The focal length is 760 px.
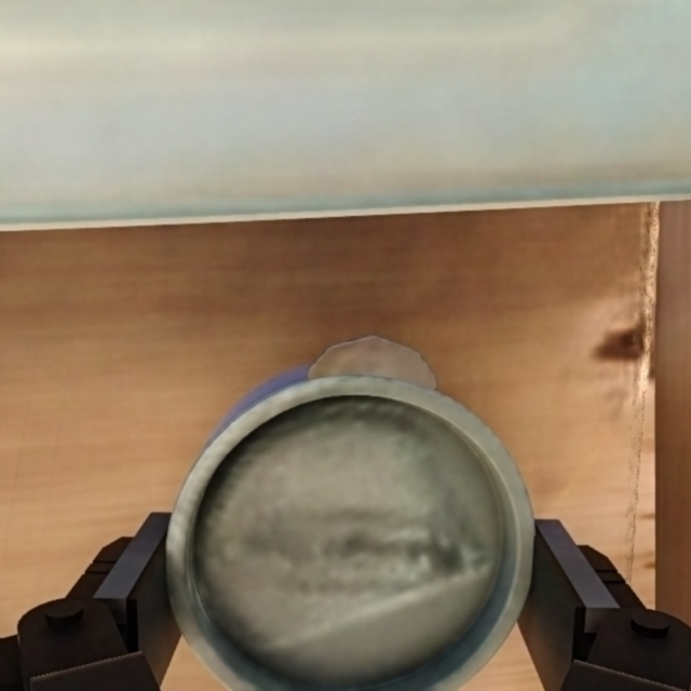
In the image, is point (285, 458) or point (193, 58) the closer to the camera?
point (193, 58)

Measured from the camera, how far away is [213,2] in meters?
0.087

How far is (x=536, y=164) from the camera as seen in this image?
94 mm

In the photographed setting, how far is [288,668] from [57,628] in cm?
5.4

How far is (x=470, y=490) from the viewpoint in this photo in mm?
140

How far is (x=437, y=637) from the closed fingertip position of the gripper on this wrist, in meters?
0.021

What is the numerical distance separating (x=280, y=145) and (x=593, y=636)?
3.24 inches

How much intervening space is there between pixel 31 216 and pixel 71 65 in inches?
0.71

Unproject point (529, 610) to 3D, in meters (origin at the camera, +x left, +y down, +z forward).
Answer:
(-0.034, 0.048, 0.139)

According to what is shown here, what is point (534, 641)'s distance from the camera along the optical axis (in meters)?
0.135

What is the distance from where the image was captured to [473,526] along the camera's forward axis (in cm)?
14.2

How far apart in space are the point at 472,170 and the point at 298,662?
0.320 feet

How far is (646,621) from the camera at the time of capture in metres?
0.103

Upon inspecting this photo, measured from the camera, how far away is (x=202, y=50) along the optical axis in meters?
0.087

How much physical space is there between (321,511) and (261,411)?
2.4cm

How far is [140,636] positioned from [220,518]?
0.087ft

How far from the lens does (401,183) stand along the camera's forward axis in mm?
93

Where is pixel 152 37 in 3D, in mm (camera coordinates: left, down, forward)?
(22, -35, 87)

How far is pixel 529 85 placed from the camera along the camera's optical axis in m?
0.093

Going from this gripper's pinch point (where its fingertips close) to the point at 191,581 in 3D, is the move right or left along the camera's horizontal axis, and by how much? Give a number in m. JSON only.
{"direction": "left", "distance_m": 0.029}

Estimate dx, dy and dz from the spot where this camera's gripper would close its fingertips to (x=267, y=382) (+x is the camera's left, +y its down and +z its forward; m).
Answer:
(0.017, -0.035, 0.001)

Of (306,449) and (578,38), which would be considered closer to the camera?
(578,38)

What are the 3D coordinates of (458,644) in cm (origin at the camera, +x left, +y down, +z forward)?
(-2.1, 5.7, 14.4)
